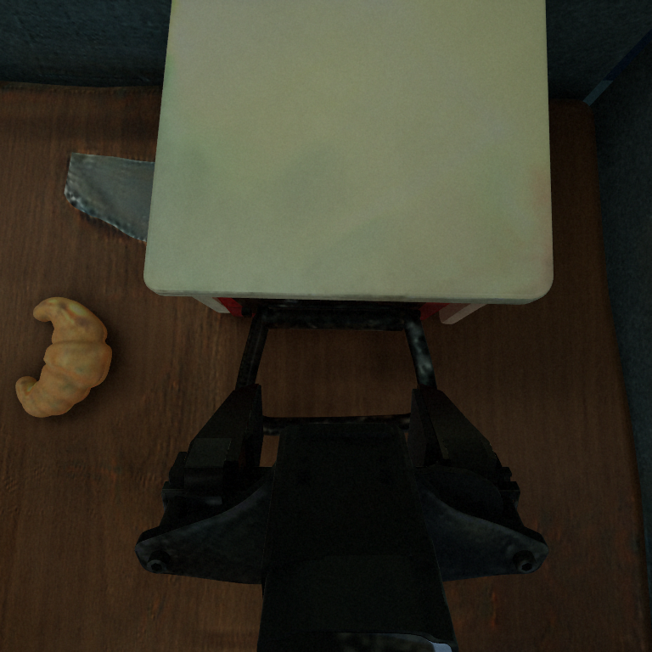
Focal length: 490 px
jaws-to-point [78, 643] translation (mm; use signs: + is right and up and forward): -135, -155, 14
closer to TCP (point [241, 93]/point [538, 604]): point [241, 93]
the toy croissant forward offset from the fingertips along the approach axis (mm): 83
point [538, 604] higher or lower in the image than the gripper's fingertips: lower
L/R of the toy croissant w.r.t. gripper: left
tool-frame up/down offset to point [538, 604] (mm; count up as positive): -144
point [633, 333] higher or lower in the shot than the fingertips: higher
